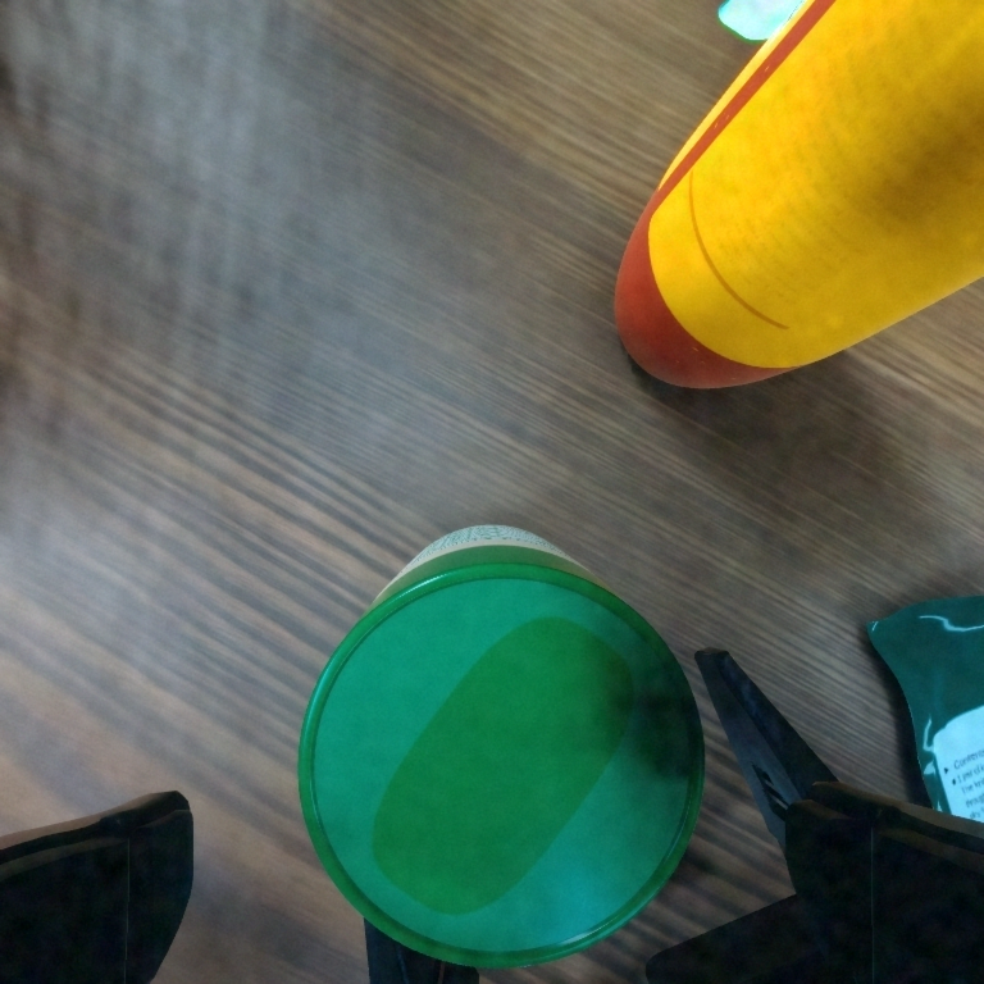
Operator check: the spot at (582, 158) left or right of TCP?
right
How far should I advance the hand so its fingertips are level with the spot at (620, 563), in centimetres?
roughly 10.0cm
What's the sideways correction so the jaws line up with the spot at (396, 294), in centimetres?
3.1cm left
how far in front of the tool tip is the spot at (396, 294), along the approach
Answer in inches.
roughly 3.9in
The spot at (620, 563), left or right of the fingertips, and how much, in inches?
1.7in right
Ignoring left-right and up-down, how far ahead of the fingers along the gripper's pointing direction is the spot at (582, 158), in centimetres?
roughly 10.2cm
